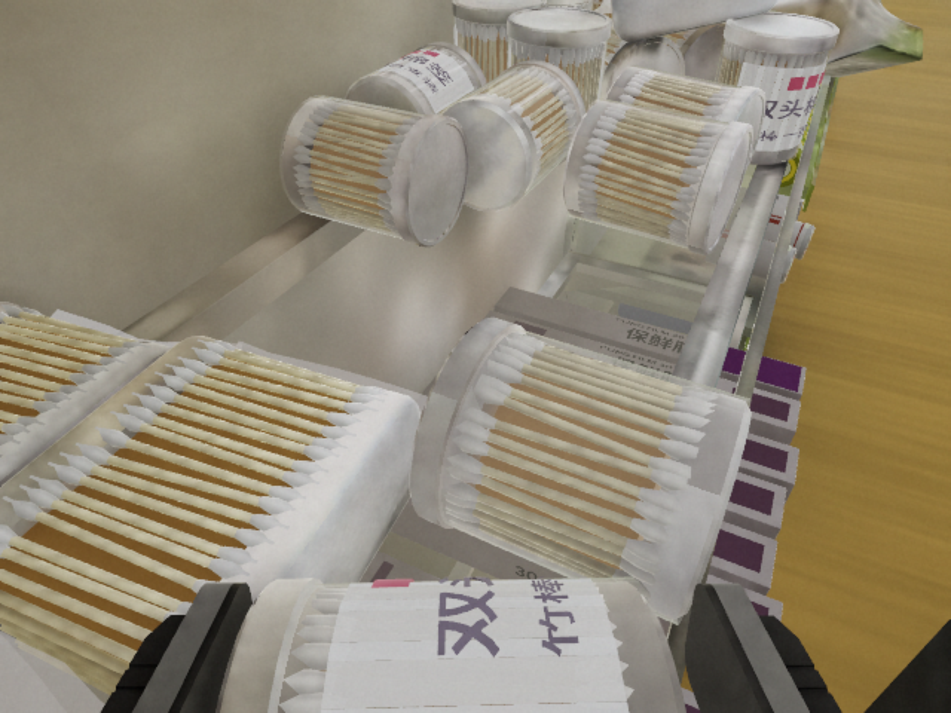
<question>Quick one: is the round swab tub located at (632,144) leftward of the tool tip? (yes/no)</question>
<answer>No</answer>
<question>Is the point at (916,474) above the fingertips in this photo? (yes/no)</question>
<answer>Yes</answer>
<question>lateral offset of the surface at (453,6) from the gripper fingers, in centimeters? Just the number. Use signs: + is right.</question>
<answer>-1.3</answer>
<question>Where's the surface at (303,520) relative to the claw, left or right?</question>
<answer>left</answer>
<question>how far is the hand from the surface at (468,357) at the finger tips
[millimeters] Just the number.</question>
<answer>59</answer>
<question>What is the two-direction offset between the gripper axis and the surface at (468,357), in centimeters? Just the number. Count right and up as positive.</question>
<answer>-0.1, 2.9</answer>
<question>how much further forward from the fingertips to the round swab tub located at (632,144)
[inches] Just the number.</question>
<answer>8.0</answer>
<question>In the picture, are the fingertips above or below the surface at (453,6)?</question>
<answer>Below</answer>
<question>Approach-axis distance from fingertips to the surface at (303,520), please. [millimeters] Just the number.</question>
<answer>23</answer>
